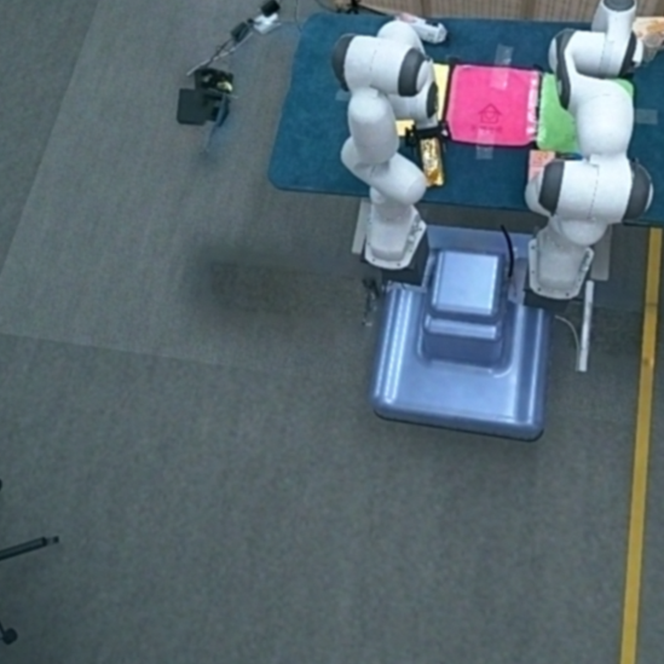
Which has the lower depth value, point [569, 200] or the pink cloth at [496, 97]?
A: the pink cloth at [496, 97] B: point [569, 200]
B: point [569, 200]
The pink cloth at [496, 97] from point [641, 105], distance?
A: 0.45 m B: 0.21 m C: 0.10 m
A: 0.45 m
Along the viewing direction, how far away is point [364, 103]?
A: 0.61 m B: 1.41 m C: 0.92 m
B: 1.41 m
